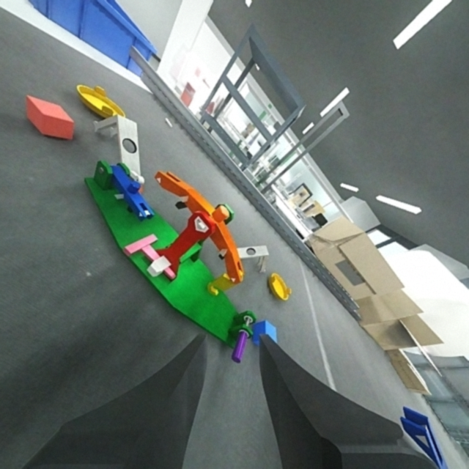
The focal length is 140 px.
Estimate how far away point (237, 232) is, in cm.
51.3
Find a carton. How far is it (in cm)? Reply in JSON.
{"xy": [344, 253], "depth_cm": 86.2}
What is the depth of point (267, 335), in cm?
8.9
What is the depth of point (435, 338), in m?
1.027
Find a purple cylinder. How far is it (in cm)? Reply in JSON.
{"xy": [237, 350], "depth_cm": 20.3}
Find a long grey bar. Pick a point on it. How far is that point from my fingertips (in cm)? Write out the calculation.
Where the fingertips would meet: pixel (233, 348), depth: about 9.2 cm
Long grey bar: pixel (168, 92), depth: about 68.6 cm
Ahead = object depth - fingertip depth = 68.6 - 9.2 = 59.4 cm
Right of the fingertips: about -32.8 cm
Down from the fingertips: about -78.8 cm
Distance = sqrt(ahead^2 + right^2 + down^2) = sqrt(59.4^2 + (-32.8)^2 + (-78.8)^2) = 104.0 cm
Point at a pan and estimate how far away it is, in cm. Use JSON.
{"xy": [105, 107], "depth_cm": 32.2}
